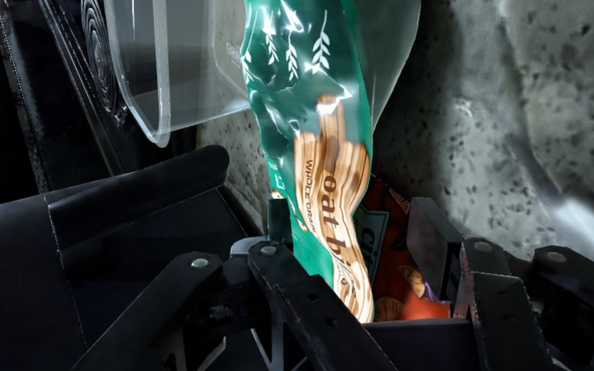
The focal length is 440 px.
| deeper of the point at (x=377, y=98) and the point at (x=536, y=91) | The point at (x=377, y=98) |
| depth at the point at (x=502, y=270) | 11.4 centimeters |
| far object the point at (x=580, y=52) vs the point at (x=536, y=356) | The point at (x=580, y=52) |
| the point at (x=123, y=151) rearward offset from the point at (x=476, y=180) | 39.1 centimeters |
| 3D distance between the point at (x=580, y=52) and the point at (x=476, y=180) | 6.3 centimeters |
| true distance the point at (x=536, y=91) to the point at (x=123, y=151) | 52.5 centimeters |
